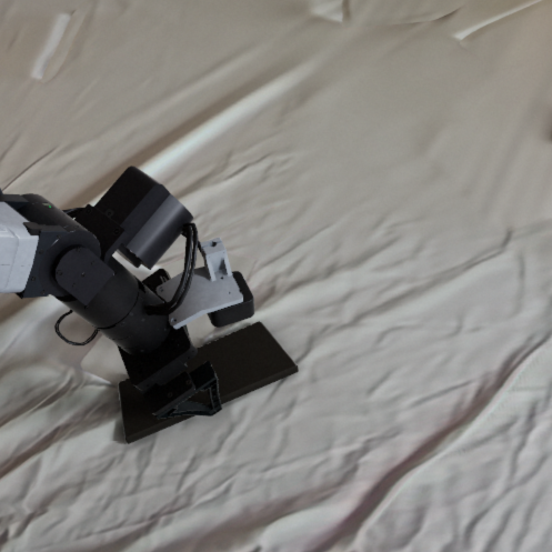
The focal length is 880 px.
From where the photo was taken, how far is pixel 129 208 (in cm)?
71.4

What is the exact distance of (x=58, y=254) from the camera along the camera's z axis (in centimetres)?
65.3

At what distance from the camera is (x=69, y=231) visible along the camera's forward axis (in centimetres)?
65.4

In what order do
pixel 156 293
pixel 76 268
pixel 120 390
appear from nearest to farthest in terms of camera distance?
pixel 76 268 → pixel 156 293 → pixel 120 390

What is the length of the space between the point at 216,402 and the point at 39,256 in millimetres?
269

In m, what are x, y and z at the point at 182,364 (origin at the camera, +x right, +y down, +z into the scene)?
(-0.084, 0.079, 0.784)

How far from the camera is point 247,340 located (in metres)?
0.91

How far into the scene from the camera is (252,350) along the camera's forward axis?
900 millimetres

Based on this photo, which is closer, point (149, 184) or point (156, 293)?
point (149, 184)

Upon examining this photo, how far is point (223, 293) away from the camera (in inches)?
31.14

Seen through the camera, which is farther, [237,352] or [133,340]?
[237,352]

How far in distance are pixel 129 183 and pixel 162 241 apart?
2.17 inches

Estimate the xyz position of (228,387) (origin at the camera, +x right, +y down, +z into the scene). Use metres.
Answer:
(-0.048, 0.111, 0.874)

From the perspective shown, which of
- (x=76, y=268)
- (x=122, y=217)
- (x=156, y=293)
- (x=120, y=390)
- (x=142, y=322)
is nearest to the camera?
(x=76, y=268)

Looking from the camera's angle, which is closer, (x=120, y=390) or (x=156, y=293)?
(x=156, y=293)

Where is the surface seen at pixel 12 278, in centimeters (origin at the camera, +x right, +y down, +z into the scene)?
(-19.0, 0.2, 63.4)

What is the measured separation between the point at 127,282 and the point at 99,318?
0.124 feet

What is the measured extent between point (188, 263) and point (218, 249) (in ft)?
0.22

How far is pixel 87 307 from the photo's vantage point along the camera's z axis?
71.4cm

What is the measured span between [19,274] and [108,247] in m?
0.09

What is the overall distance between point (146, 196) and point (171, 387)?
180 millimetres

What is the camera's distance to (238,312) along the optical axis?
797 mm

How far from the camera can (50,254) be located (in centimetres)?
65.0
